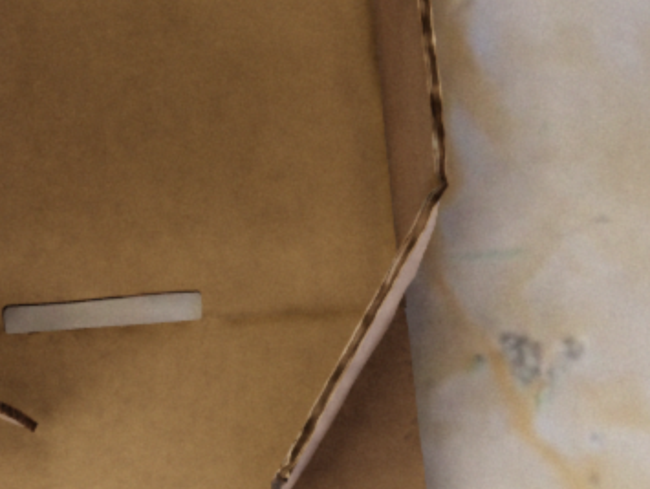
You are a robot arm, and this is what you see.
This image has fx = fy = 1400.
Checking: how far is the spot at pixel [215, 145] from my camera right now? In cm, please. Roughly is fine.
Estimated at 21 centimeters.
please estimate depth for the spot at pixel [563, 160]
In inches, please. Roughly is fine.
Depth: 9 inches.
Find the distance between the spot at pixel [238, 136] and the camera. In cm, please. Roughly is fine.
21 centimeters.
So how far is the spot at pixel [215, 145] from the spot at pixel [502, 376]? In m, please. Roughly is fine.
Around 0.06 meters.
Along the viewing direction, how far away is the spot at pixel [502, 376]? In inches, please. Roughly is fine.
8 inches, roughly.
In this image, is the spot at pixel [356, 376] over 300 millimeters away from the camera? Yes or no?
no
